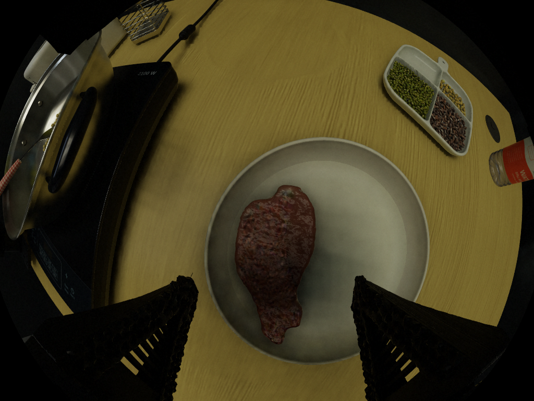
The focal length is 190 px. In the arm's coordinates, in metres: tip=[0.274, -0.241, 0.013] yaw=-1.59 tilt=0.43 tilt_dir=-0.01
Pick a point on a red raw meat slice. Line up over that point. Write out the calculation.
Red raw meat slice: pixel (266, 251)
Where the gripper would land: (276, 263)
Offset right in the image ≈ -0.008 m
Offset up in the image ≈ 0.011 m
Image right, in the arm's axes = (cos(yaw), sin(yaw)) = (cos(-1.59), sin(-1.59)) = (-0.019, -1.000)
Image up, in the arm's axes = (-sin(yaw), cos(yaw)) = (1.000, -0.019)
Move = offset right × image right + offset up × image up = -0.008 × (-0.019, -1.000) + 0.011 × (1.000, -0.019) = (0.011, 0.008) m
New position = tip + move = (0.274, -0.241) + (0.011, 0.008) = (0.285, -0.233) m
Length of the move = √(0.011² + 0.008²) = 0.014 m
Already lined up (within 0.02 m)? 0.014 < 0.02, so yes
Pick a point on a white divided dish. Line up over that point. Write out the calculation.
White divided dish: pixel (450, 105)
Where the gripper would land: (276, 263)
Offset right in the image ≈ 0.264 m
Offset up in the image ≈ 0.193 m
Image right, in the arm's axes = (cos(yaw), sin(yaw)) = (cos(-1.59), sin(-1.59)) = (-0.019, -1.000)
Image up, in the arm's axes = (-sin(yaw), cos(yaw)) = (1.000, -0.019)
Move = offset right × image right + offset up × image up = 0.264 × (-0.019, -1.000) + 0.193 × (1.000, -0.019) = (0.188, -0.268) m
New position = tip + move = (0.274, -0.241) + (0.188, -0.268) = (0.462, -0.509) m
Length of the move = √(0.188² + (-0.268)²) = 0.327 m
Already lined up (within 0.02 m)? 0.327 ≥ 0.02, so no
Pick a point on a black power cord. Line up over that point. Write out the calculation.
Black power cord: pixel (183, 34)
Where the gripper would land: (276, 263)
Offset right in the image ≈ -0.135 m
Offset up in the image ≈ 0.315 m
Image right, in the arm's axes = (cos(yaw), sin(yaw)) = (cos(-1.59), sin(-1.59)) = (-0.019, -1.000)
Image up, in the arm's axes = (-sin(yaw), cos(yaw)) = (1.000, -0.019)
Move = offset right × image right + offset up × image up = -0.135 × (-0.019, -1.000) + 0.315 × (1.000, -0.019) = (0.318, 0.129) m
New position = tip + move = (0.274, -0.241) + (0.318, 0.129) = (0.592, -0.112) m
Length of the move = √(0.318² + 0.129²) = 0.343 m
Already lined up (within 0.02 m)? 0.343 ≥ 0.02, so no
